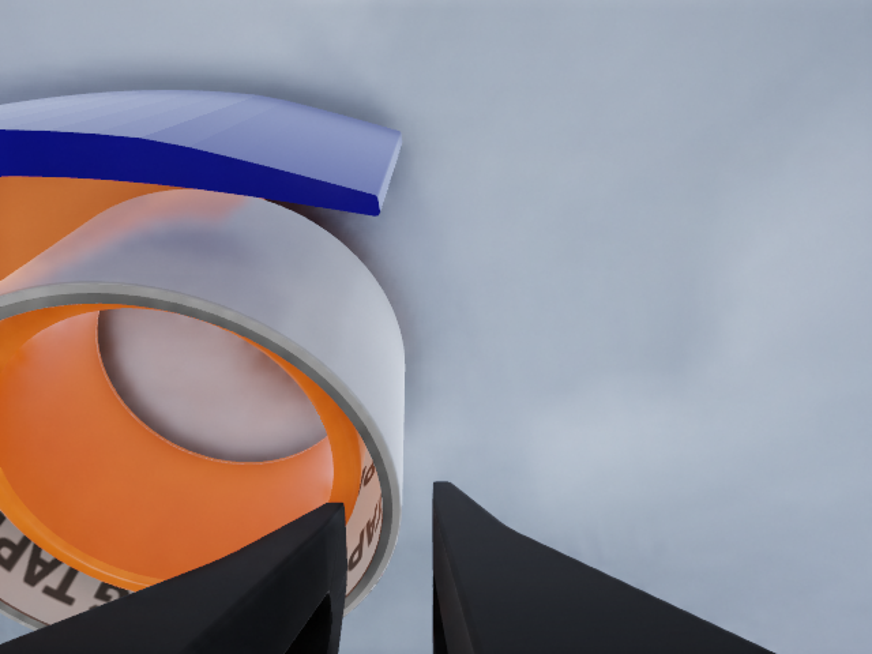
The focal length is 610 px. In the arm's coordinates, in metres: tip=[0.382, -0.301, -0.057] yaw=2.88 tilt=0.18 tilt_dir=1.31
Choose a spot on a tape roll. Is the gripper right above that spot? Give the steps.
Tape roll: pixel (228, 259)
Going straight down, the gripper lands at: (391, 505)
Offset right in the picture ≈ -0.025 m
Offset up in the picture ≈ 0.040 m
Picture right, in the arm's axes = (cos(yaw), sin(yaw)) = (cos(2.88), sin(2.88)) = (-0.966, 0.259)
Picture up, in the arm's axes = (-sin(yaw), cos(yaw)) = (-0.259, -0.966)
Move = offset right × picture right + offset up × picture up = -0.025 × (-0.966, 0.259) + 0.040 × (-0.259, -0.966) = (0.014, -0.045) m
Goal = tip + move = (0.382, -0.301) + (0.014, -0.045) = (0.396, -0.346) m
Distance to move = √(0.014² + (-0.045)²) = 0.047 m
Lined up (within 0.02 m)? 0.047 ≥ 0.02, so no
